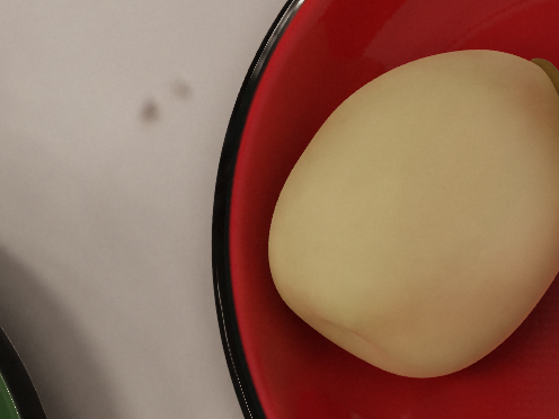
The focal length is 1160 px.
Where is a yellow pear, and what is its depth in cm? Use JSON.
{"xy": [432, 291], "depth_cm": 26.5}
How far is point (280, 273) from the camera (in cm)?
28.8
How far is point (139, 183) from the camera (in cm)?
34.2
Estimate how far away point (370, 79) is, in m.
0.338
